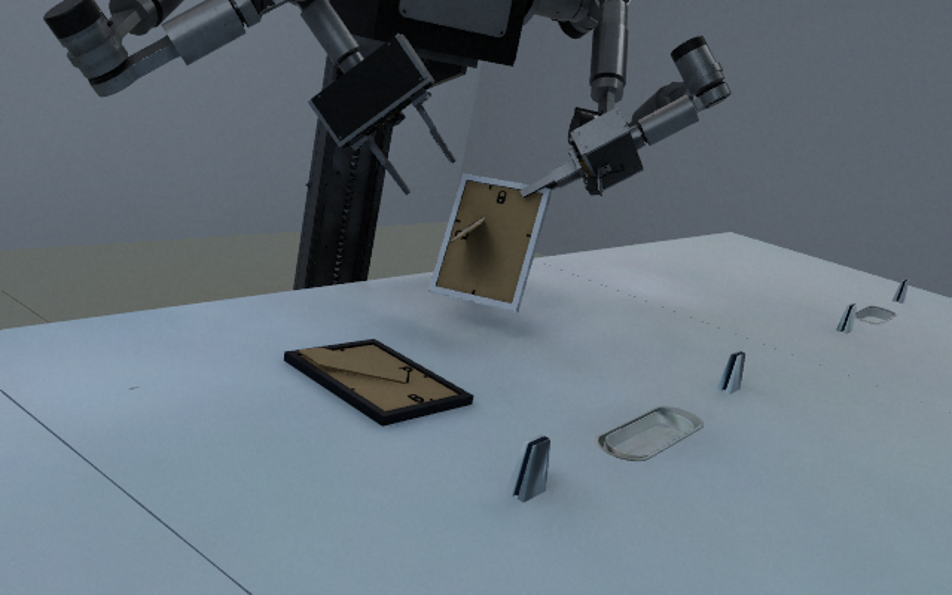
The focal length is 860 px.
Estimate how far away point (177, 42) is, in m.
1.101
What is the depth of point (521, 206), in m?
1.336
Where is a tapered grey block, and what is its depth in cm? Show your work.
Pixel: (537, 448)
Edges: (521, 501), (545, 437)
Size in the image = sqrt((545 - 521)^2 + (501 - 437)^2) = 68 px
Actual size ≈ 6.9 cm
Distance from the camera = focal length * actual size / size in the image = 860 * 6.9 / 68 = 87.3 cm
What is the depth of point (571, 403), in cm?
115.4
